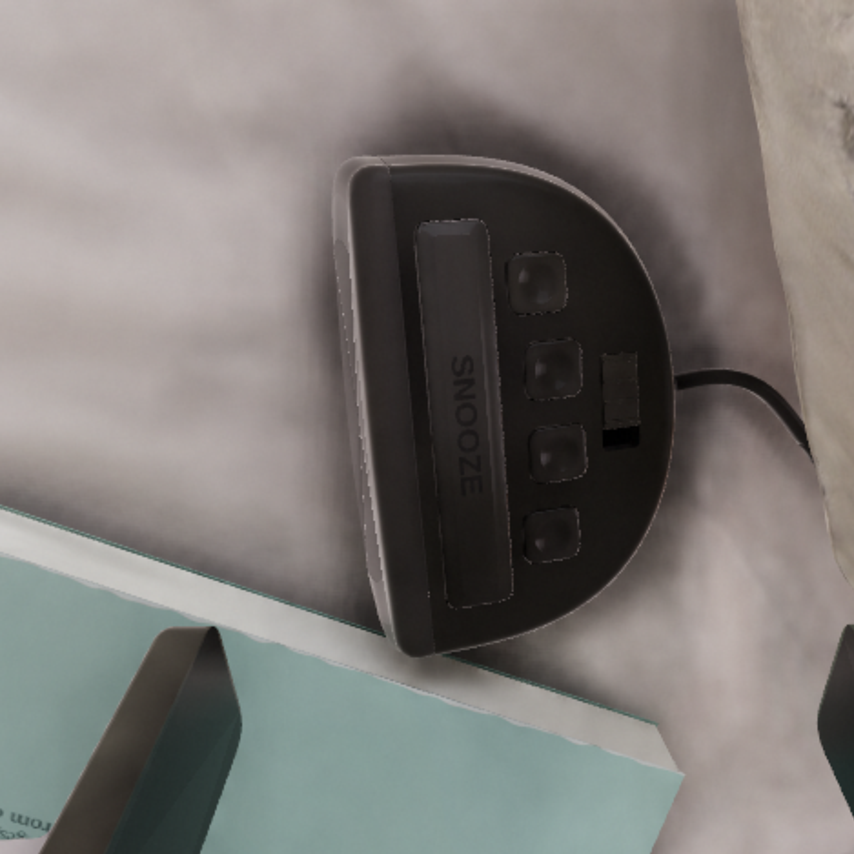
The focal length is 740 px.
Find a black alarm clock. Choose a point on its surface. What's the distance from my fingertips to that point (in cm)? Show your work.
Where the fingertips would meet: pixel (526, 617), depth ≈ 10.9 cm
Black alarm clock: pixel (565, 326), depth ≈ 13.4 cm
Ahead = object depth - fingertip depth = 13.4 - 10.9 = 2.5 cm
Right of the fingertips ≈ 0.8 cm
Down from the fingertips ≈ -4.6 cm
Total distance = sqrt(ahead^2 + right^2 + down^2) = sqrt(2.5^2 + 0.8^2 + (-4.6)^2) = 5.3 cm
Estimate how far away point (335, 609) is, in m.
0.172
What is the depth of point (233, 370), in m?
0.164
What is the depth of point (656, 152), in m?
0.154
